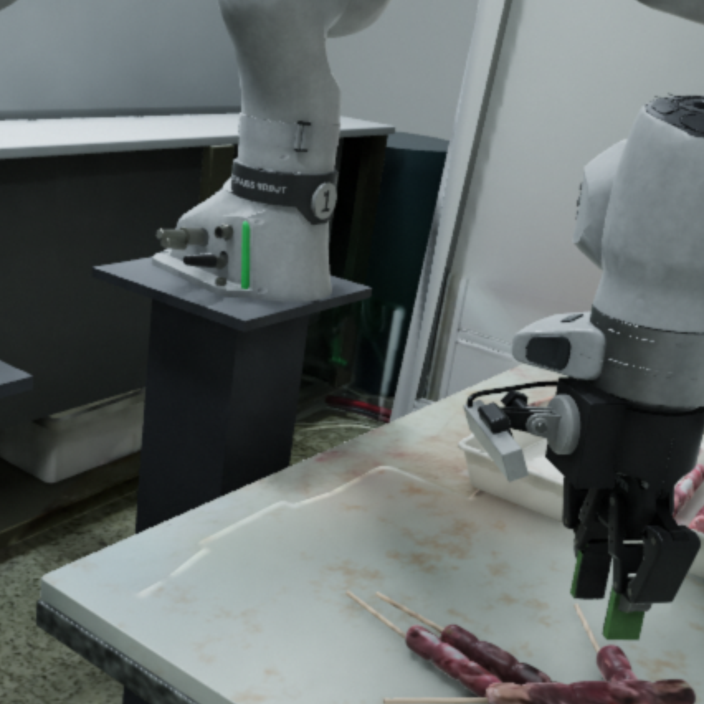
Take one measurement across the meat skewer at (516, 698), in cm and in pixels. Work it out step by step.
True size ~ 21.8 cm
Opposite edges: (383, 701), (695, 694)
Size in the image = sqrt((695 - 383)**2 + (701 - 694)**2) = 312 px
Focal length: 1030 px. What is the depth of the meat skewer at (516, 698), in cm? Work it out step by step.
Distance from the camera = focal length * true size / size in the image = 1030 * 21.8 / 312 = 72.0 cm
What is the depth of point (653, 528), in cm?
64.9
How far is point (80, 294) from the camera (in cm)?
244.8
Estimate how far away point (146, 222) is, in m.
2.54
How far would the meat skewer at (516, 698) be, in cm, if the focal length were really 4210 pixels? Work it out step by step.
Distance from the camera = focal length * true size / size in the image = 4210 * 21.8 / 312 = 294.2 cm
